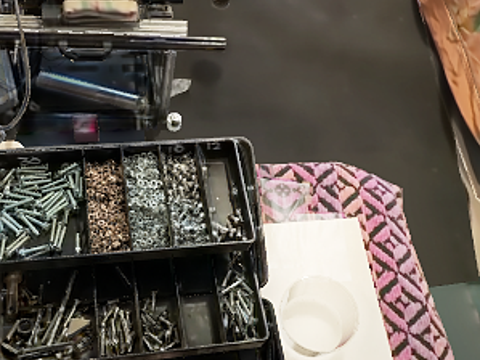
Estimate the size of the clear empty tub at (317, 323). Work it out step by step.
Physical size ≈ 9.9 cm
Edges: (319, 275), (319, 356)
Apparent size = 356 − 275 = 81 px
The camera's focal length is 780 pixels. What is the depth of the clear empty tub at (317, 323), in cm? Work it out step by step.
Distance = focal length × physical size ÷ apparent size = 780 × 9.9 ÷ 81 = 95.3 cm
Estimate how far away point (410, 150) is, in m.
2.045
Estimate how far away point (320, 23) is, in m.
2.213
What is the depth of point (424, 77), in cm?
217.3
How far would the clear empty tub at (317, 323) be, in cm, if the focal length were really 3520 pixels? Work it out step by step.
Distance = focal length × physical size ÷ apparent size = 3520 × 9.9 ÷ 81 = 430.2 cm
